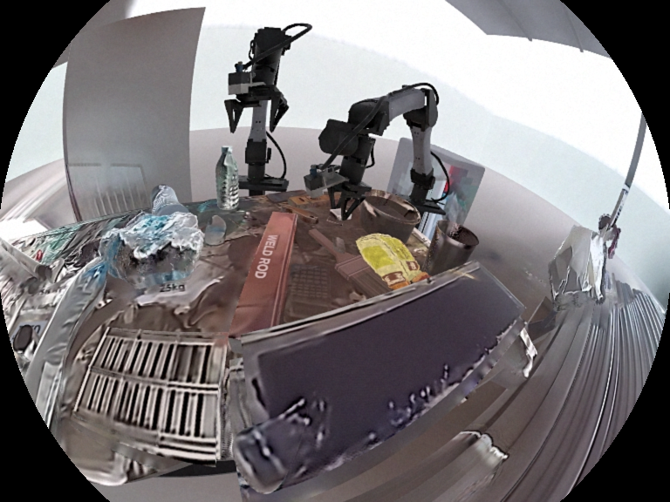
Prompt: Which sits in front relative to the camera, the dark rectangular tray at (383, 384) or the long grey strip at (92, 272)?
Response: The dark rectangular tray

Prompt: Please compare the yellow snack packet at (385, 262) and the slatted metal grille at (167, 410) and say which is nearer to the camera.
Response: The slatted metal grille

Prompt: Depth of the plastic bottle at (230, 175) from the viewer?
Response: 56 centimetres

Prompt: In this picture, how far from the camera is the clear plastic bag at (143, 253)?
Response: 32 centimetres

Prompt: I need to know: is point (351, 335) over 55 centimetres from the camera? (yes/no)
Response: No

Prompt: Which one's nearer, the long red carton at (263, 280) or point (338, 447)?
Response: Point (338, 447)

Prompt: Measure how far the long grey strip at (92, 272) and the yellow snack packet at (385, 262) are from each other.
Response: 60 centimetres

